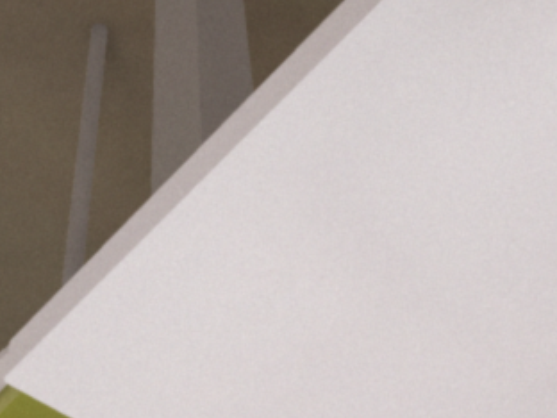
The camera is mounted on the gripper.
Operator: Along the viewing direction, how far away is point (75, 199)?
Robot: Maybe 105.9 cm.
Operator: Would point (86, 202) be more than 43 cm from the camera in this shot? (yes/no)
Robot: yes
Operator: the camera and point (83, 145) more than 50 cm apart? (yes/no)
Robot: yes
Operator: What is the depth value of point (77, 243)?
Robot: Depth: 102.3 cm.
Operator: How far back from the lens is point (72, 222)?
Robot: Roughly 104.1 cm from the viewpoint.
Operator: Based on this photo, what's the distance between point (83, 145) and point (86, 202)?
Robot: ~7.2 cm
